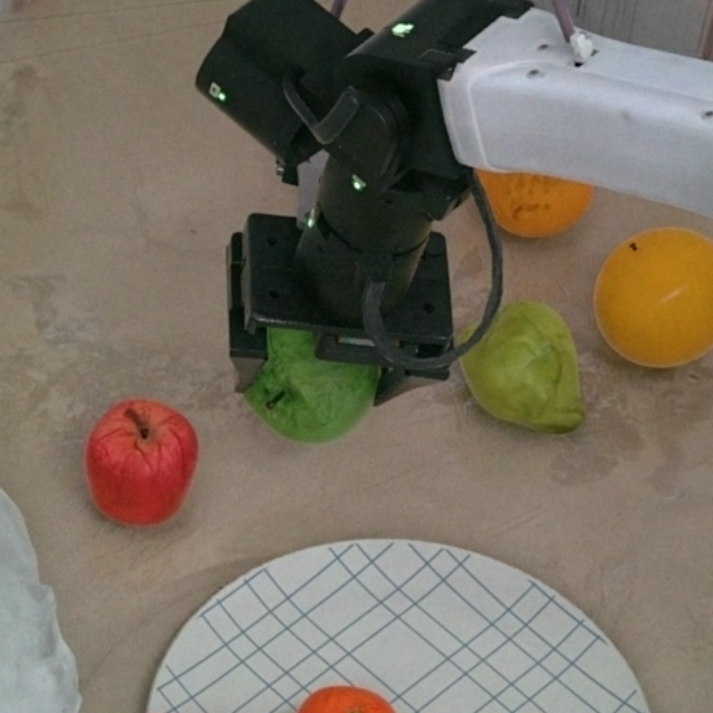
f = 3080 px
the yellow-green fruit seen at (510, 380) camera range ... 5.4 feet.
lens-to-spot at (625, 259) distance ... 5.5 feet.
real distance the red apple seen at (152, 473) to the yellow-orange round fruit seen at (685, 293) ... 1.0 feet.
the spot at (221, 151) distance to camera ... 5.9 feet.
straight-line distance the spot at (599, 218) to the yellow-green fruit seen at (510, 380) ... 0.6 feet.
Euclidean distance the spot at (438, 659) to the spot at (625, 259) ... 0.8 feet.
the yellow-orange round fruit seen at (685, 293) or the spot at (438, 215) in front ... The spot at (438, 215).
